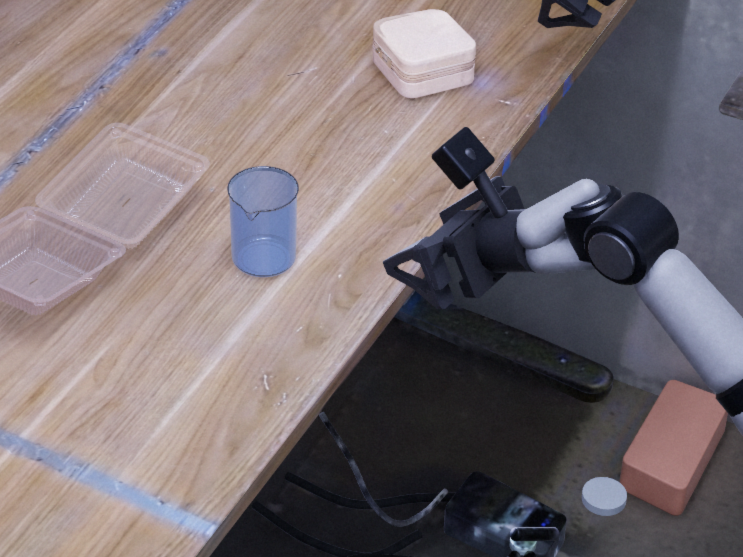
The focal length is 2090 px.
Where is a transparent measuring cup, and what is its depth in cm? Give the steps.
Position in the image: (265, 237)
Opposite edges: (263, 166), (263, 276)
Size in the image = 276 - 166 = 110 px
Physical size: about 11.4 cm
Depth = focal length * physical size / size in the image = 2090 * 11.4 / 110 = 216.6 cm
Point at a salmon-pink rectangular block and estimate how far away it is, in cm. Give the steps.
Position in the image: (663, 444)
Opposite edges: (641, 428), (708, 462)
Size in the image = sqrt((708 - 641)^2 + (462 - 428)^2) = 75 px
Physical size: about 11.4 cm
Depth = focal length * physical size / size in the image = 2090 * 11.4 / 75 = 317.7 cm
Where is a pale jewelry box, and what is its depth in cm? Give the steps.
Position in the image: (445, 57)
Opposite edges: (374, 62), (475, 44)
Size in the image = sqrt((475 - 374)^2 + (62 - 44)^2) = 103 px
Physical size: about 12.5 cm
Depth = focal length * physical size / size in the image = 2090 * 12.5 / 103 = 253.6 cm
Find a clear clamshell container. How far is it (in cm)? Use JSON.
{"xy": [141, 166], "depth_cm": 229.5}
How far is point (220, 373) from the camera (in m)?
2.058
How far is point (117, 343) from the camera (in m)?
2.095
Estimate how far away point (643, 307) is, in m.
3.173
